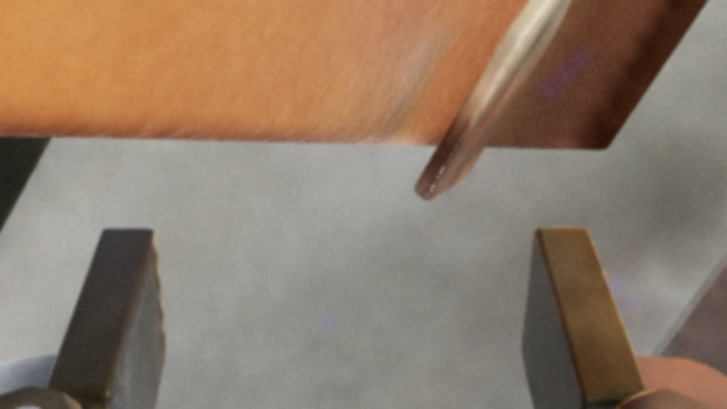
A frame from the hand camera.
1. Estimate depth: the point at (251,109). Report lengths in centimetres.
approx. 9.4 centimetres
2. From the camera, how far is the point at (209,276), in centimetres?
approx. 101.0 centimetres
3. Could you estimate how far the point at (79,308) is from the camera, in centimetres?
approx. 13.4 centimetres
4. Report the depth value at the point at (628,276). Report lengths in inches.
approx. 35.7 inches
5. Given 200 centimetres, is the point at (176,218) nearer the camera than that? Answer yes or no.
yes
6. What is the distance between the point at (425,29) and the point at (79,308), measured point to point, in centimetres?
approx. 5.3 centimetres
